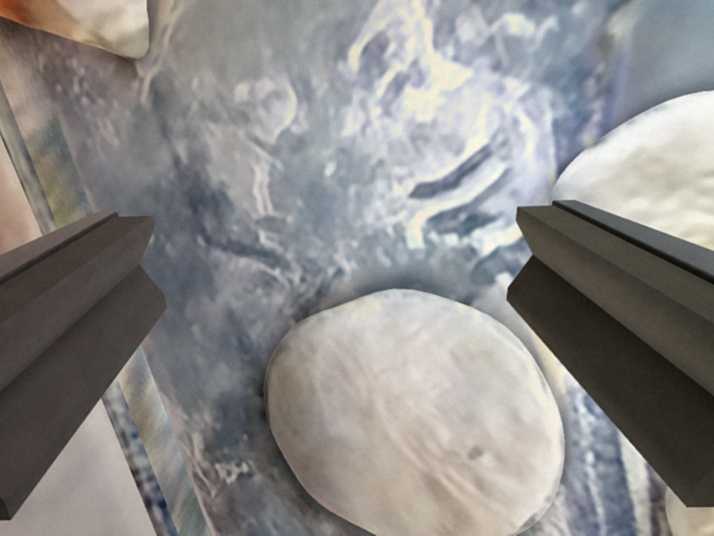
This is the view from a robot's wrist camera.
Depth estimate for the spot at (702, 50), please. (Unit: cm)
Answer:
The depth is 19.5 cm.
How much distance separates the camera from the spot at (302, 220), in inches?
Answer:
9.6 in, roughly.
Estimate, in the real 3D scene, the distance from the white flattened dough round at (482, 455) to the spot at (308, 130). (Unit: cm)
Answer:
About 17.9 cm apart.
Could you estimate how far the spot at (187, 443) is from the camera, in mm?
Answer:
Maybe 282 mm.
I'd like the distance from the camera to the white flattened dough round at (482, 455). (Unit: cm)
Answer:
22.8 cm from the camera.
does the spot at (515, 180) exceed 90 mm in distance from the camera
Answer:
yep
